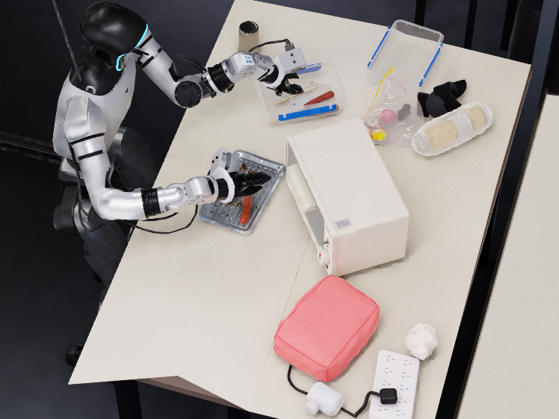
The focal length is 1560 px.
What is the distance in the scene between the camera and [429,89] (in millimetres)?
3829

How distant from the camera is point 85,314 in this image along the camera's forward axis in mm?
4345

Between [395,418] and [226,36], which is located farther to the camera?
[226,36]

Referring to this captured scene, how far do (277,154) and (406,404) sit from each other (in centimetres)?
74.6

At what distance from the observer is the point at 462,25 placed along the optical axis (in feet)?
16.442

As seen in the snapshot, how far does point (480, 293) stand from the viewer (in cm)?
438.8

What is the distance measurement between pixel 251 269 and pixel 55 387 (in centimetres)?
94.8

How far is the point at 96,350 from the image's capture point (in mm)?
3378

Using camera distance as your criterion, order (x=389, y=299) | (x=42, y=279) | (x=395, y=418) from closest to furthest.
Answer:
(x=395, y=418) < (x=389, y=299) < (x=42, y=279)

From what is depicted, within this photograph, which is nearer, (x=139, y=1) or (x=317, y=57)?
(x=317, y=57)

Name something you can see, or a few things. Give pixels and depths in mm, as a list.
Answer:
- coral-pink fabric bag (311, 326): 3326 mm
- white toaster oven (371, 203): 3389 mm
- white power strip (397, 371): 3315 mm

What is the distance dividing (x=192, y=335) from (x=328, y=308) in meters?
0.306

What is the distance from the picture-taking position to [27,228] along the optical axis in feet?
14.842

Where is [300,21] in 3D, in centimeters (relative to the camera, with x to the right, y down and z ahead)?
(5.2, -47.9, 397.0)

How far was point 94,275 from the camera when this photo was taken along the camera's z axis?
14.456 feet

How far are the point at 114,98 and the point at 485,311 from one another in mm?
1333

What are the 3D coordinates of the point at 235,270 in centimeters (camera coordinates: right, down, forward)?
(-10.0, 13.8, 350.5)

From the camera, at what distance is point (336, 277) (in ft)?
11.217
